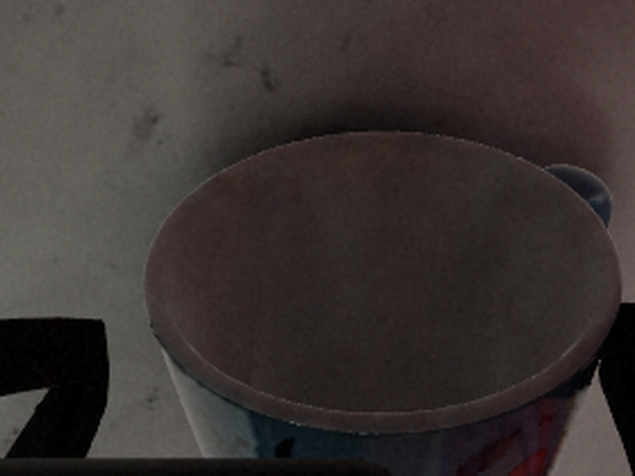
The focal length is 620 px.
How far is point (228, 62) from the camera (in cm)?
13.1
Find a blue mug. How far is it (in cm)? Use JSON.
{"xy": [454, 299], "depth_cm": 15.6}
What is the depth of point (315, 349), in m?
0.17
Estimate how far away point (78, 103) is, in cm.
12.7
